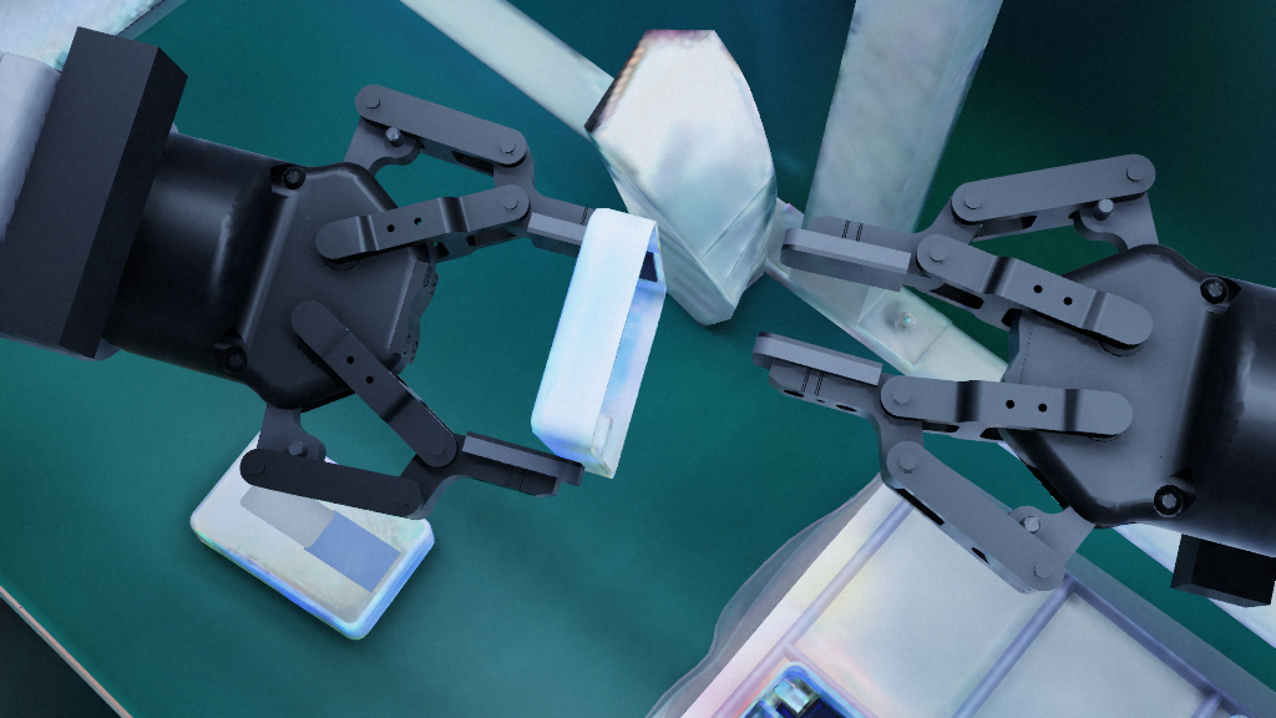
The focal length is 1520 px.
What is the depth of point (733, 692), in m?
0.721
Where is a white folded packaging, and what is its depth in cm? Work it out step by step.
Location: (692, 178)
Opposite edges: (635, 46), (755, 281)
Apparent size = √((755 - 635)² + (281 - 46)²) = 264 px
Actual size ≈ 15.0 cm
Distance = focal length × actual size / apparent size = 1520 × 15.0 / 264 = 86.4 cm
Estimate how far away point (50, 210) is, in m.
0.432
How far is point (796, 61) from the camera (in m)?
0.940
